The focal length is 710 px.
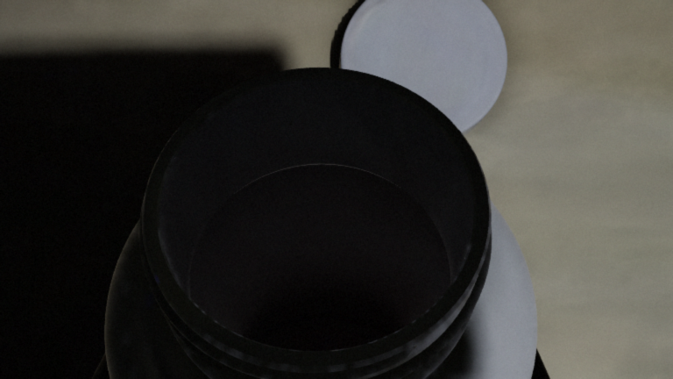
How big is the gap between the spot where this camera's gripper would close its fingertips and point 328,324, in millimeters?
34

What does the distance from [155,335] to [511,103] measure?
0.12 metres

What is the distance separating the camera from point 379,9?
0.549 ft

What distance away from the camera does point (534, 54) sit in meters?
0.18

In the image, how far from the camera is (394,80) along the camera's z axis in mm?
166

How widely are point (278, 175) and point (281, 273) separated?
36 mm

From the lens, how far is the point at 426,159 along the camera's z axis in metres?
0.08

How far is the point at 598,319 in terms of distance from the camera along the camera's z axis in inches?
6.84

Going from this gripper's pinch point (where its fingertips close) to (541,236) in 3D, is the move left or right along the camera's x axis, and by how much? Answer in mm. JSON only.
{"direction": "right", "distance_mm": 53}

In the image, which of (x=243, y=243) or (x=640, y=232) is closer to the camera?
(x=243, y=243)

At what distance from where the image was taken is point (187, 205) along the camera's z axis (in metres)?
0.08

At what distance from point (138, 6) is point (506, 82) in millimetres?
94

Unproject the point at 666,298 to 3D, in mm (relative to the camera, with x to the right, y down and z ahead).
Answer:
(81, 27, 174)

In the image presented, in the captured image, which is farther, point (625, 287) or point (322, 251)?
point (625, 287)

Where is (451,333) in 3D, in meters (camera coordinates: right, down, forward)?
(0.011, 0.014, 0.068)

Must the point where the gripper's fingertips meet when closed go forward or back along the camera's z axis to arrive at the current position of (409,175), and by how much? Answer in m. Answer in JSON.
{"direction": "back", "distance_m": 0.039}

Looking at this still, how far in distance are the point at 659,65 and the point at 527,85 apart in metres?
0.03

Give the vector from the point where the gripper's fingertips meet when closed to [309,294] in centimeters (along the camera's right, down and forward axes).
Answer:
(-0.4, -0.4, 3.0)

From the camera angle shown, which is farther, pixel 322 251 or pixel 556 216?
pixel 556 216

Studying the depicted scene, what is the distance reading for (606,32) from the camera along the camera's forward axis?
0.18 metres

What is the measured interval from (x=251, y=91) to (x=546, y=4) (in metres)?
0.12

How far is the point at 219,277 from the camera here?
0.13m

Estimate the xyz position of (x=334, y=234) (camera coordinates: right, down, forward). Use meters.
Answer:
(0.000, 0.009, 0.134)

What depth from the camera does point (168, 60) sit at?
0.581ft
